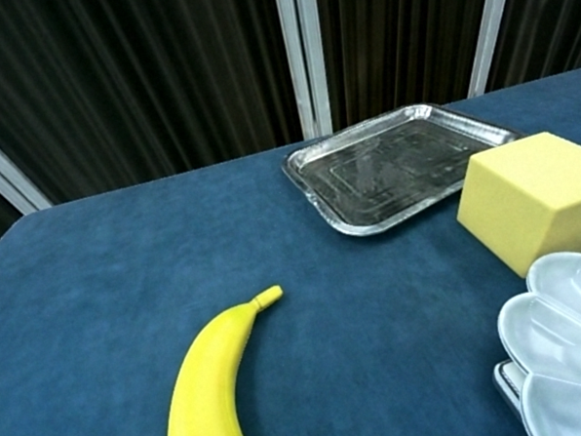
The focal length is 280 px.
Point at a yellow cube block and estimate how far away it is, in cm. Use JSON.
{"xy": [572, 209], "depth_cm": 16.5}
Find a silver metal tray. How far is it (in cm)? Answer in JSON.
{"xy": [426, 149], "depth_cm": 35.0}
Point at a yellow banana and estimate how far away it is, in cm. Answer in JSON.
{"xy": [205, 368], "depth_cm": 16.1}
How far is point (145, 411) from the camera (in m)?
0.175
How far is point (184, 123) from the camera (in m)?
0.460
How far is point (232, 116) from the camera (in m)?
0.475
